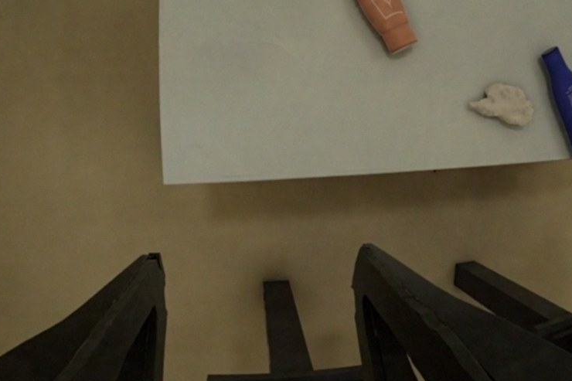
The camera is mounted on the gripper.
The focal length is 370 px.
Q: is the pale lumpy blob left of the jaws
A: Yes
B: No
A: B
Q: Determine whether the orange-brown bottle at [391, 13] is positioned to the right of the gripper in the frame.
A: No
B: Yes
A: B
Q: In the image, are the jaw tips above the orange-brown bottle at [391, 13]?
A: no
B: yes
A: A
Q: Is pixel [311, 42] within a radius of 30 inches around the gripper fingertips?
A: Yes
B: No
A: A
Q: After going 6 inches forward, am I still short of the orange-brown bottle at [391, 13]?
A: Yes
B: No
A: A
